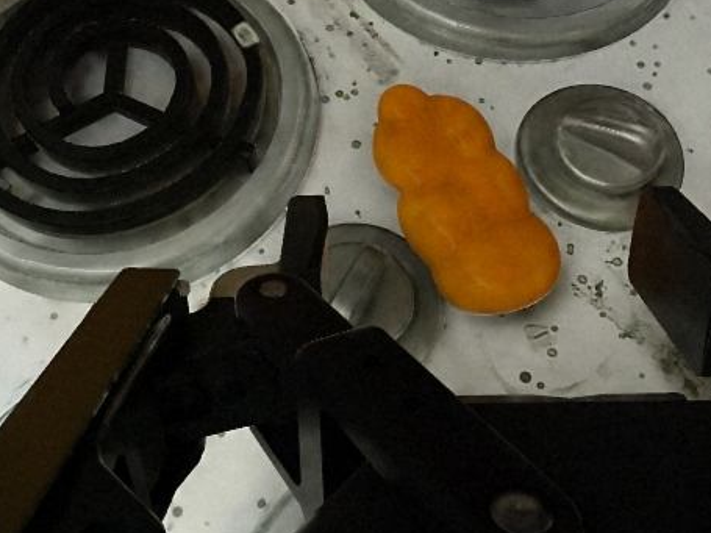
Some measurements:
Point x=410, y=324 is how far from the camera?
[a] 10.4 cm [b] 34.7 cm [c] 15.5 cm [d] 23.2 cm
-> d
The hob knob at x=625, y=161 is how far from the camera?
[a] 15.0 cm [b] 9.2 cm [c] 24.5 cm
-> c
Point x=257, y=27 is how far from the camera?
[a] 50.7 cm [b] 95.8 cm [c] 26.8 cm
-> c
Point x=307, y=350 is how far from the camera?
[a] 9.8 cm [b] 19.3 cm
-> a
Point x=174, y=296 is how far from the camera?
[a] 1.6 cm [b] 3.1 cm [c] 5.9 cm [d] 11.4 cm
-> d
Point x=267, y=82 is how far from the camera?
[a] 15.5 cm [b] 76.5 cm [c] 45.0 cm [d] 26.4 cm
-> d
